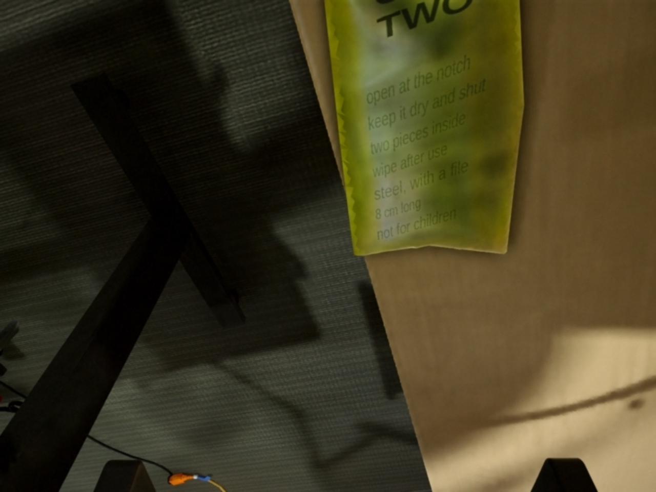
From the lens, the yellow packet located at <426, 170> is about 6 inches away.
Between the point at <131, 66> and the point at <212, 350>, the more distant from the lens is the point at <212, 350>.
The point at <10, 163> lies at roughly 40 inches from the camera.
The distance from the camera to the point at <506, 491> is 11 inches.
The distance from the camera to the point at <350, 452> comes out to 65 inches.
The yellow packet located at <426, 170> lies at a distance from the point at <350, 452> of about 67 inches.
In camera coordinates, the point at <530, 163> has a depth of 6 inches.
